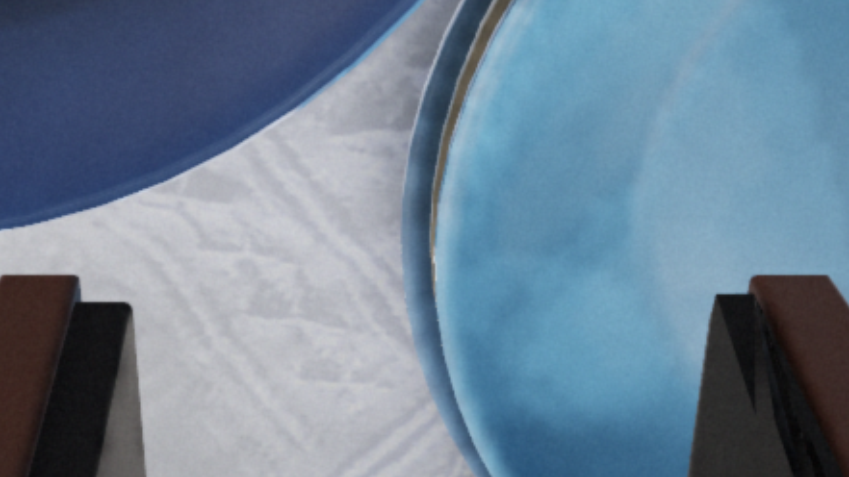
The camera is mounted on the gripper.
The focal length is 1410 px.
(1) Do you know how far the fingertips are from the point at column 757, row 12?
a. 9.2 inches
b. 5.7 inches
c. 3.5 inches
Solution: b
